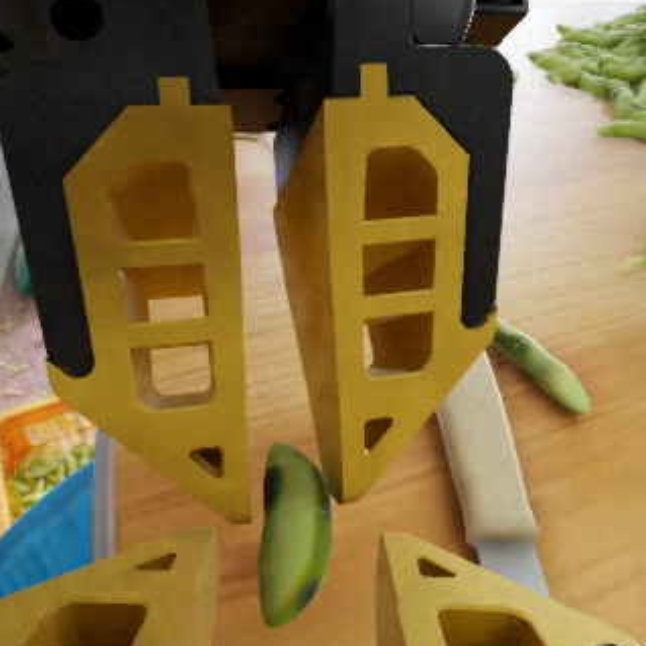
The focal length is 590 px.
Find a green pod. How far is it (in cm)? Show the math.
Location: (282, 551)
Edge pixels: (257, 567), (328, 567)
Span in pixels = 328 − 257 = 71 px
Real span ≈ 1.0 cm
Distance from the camera = focal length × real span ÷ span in pixels = 590 × 1.0 ÷ 71 = 8.3 cm
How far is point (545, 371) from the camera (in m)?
0.213
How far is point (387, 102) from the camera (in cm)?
7.6
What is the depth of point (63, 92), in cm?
6.8
